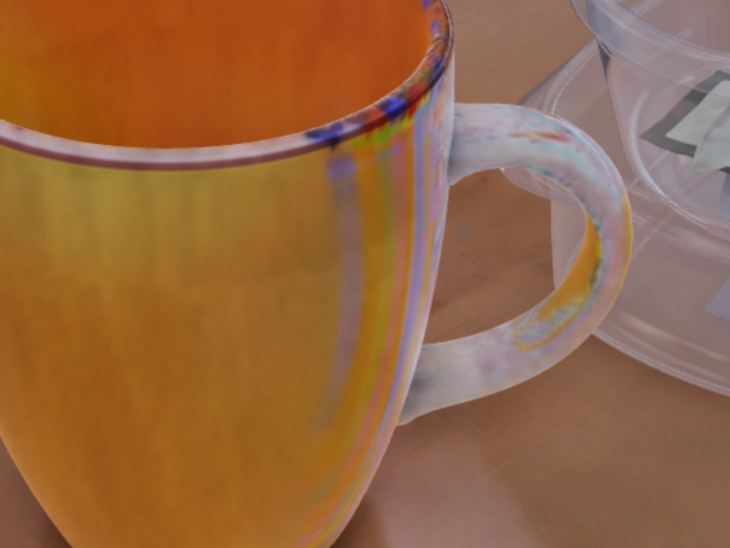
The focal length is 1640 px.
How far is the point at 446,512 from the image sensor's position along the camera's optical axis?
0.320 metres

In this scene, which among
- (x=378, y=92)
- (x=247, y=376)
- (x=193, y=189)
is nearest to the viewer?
(x=193, y=189)

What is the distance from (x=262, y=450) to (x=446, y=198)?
51mm

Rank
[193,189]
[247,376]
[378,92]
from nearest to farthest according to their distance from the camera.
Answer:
[193,189] < [247,376] < [378,92]

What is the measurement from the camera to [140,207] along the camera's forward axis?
23.3 cm

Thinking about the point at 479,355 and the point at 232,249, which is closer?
the point at 232,249

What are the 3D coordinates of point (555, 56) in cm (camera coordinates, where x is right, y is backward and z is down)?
(5.5, -47.2, -6.3)

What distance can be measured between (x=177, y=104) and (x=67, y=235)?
0.278 feet

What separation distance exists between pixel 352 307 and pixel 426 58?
0.040 m

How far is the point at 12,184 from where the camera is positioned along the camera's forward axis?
0.237m

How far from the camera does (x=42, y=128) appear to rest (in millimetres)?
306

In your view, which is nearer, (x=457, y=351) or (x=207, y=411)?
(x=207, y=411)

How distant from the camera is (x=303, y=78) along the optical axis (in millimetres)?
310

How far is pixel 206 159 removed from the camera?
0.752 ft

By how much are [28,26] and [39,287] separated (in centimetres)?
6.7

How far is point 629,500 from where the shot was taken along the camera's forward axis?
323 mm

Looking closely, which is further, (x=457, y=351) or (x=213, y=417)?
(x=457, y=351)

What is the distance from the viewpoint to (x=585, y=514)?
0.320 meters

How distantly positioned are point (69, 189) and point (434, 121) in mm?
58

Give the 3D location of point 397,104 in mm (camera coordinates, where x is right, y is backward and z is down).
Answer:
(5, -242, -25)

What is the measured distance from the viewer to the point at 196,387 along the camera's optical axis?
25.3 centimetres

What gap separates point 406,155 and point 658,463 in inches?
4.49

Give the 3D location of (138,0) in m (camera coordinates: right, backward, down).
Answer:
(-0.042, -0.304, -0.050)
